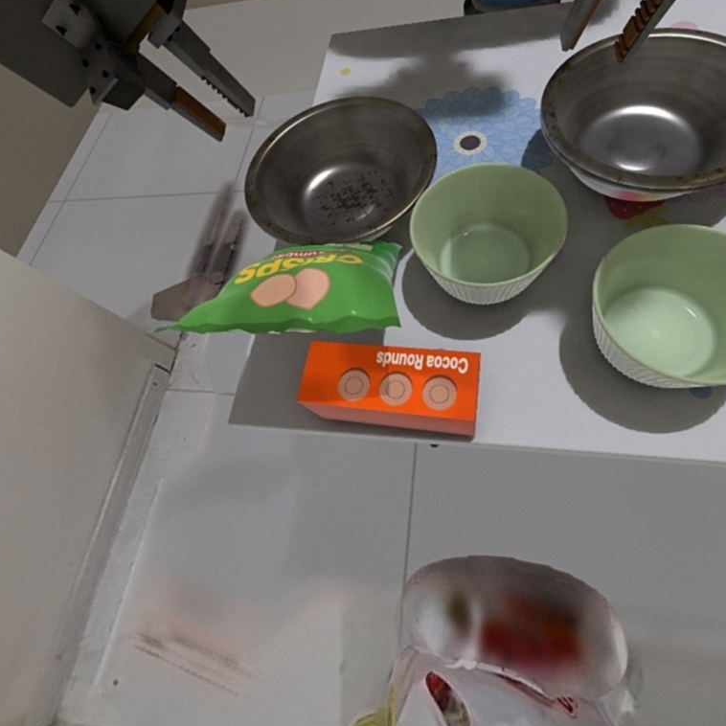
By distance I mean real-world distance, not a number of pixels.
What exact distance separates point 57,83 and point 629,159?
0.447 m

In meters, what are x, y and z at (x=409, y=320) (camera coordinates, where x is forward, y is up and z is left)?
(0.348, 0.039, -0.043)

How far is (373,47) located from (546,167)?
30.9cm

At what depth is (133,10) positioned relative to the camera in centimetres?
21.7

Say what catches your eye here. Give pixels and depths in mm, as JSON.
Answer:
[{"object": "green chips bag", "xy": [300, 294], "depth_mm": 238}, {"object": "orange snack box", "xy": [371, 377], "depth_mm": 279}, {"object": "steel bowl", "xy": [315, 167], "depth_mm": 429}, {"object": "green bowl", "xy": [683, 292], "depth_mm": 283}]

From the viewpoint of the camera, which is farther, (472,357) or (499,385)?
(499,385)

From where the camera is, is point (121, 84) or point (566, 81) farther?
point (566, 81)

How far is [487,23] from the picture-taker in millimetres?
467

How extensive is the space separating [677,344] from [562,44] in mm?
220

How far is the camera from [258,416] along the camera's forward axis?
35.3 centimetres

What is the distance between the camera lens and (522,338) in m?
0.316

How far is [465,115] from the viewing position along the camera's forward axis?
42.0 centimetres

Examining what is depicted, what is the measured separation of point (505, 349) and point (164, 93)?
0.313 metres

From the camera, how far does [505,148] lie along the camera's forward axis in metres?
0.389

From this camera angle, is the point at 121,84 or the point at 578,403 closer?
the point at 121,84

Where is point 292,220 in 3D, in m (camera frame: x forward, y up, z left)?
(0.408, 0.148, 0.070)

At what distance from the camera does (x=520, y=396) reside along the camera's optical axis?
0.985 feet

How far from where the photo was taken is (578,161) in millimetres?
293
